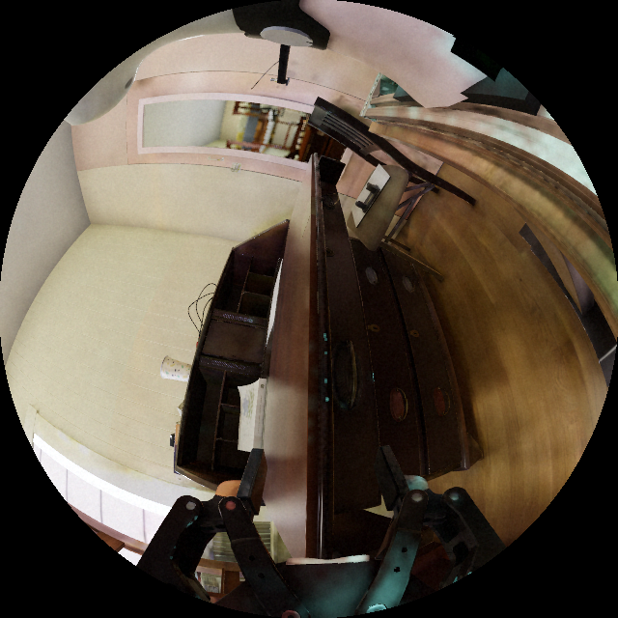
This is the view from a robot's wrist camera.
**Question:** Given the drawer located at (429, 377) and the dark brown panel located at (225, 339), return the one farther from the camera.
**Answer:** The dark brown panel.

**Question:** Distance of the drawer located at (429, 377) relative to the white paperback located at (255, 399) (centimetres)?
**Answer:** 54.8 cm.

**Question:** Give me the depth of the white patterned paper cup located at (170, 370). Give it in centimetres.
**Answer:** 60.3 cm.

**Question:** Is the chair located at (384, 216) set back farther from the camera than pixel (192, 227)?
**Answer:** No.

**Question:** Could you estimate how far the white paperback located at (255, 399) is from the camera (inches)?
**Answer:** 20.4 in.

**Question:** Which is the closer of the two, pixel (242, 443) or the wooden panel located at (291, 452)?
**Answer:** The wooden panel located at (291, 452).

